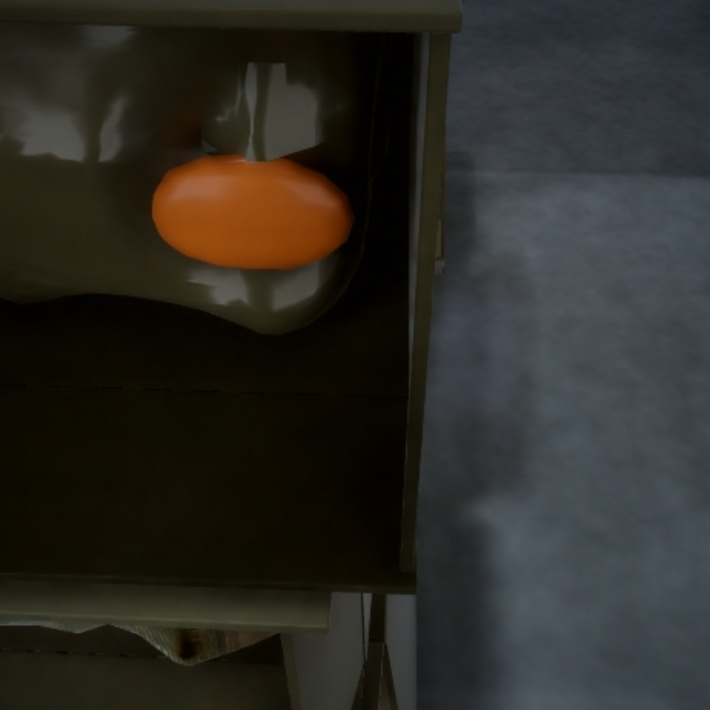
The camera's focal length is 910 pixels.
The surface at (131, 489) lies at roughly 16.6 centimeters from the camera.
Measured from the camera, the surface at (414, 564) is 15.3 centimeters away.
The depth at the surface at (497, 486) is 42.4 centimeters.
The camera is separated from the surface at (331, 338) by 19.9 centimeters.
For the surface at (159, 19) versus the surface at (315, 226), closer to the camera is the surface at (159, 19).
The distance from the surface at (497, 486) to the surface at (159, 19) is 35.7 centimeters.
The vector from the surface at (331, 338) to the surface at (414, 564) has a length of 6.2 centimeters.
